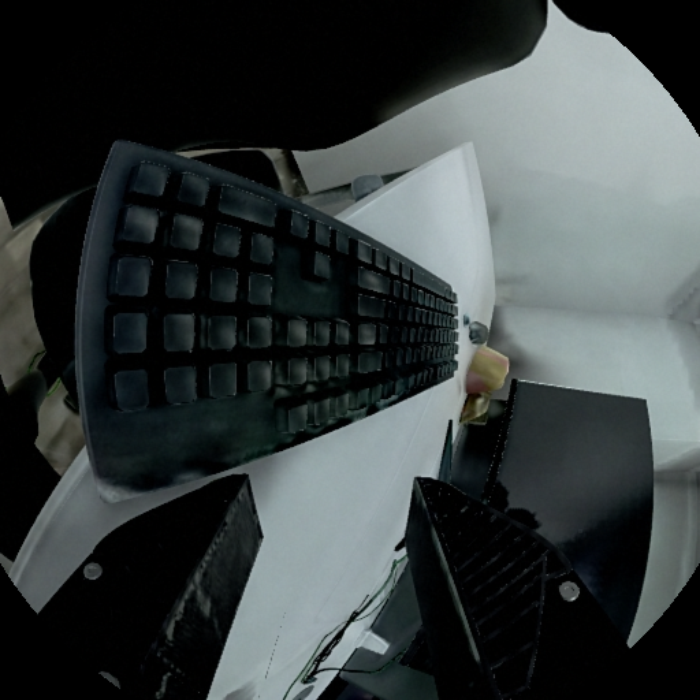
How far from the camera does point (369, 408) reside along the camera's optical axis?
0.720 ft

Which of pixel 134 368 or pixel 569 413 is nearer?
pixel 134 368

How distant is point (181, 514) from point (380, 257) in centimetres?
20.7

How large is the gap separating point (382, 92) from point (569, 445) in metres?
0.656

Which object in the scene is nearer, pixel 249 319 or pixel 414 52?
pixel 249 319

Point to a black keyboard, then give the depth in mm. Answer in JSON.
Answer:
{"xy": [245, 316], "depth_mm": 118}

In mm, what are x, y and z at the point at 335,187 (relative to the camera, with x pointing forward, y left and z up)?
(787, 45, 509)

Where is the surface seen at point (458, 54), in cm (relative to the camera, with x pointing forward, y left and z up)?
(17.2, -12.2, 33.2)

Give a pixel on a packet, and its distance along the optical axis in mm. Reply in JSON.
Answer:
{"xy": [479, 399], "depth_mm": 628}

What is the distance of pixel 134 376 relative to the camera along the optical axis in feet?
0.252

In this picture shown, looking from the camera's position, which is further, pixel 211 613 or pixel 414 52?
pixel 414 52

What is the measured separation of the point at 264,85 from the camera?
16.1cm

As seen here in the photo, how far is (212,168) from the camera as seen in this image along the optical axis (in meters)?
0.103

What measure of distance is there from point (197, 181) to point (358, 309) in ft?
0.417

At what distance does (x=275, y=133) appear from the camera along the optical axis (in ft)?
0.971

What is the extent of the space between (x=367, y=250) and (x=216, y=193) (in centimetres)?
11.9

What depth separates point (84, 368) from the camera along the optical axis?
0.220 feet

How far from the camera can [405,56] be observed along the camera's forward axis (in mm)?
172

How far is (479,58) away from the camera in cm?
17.9
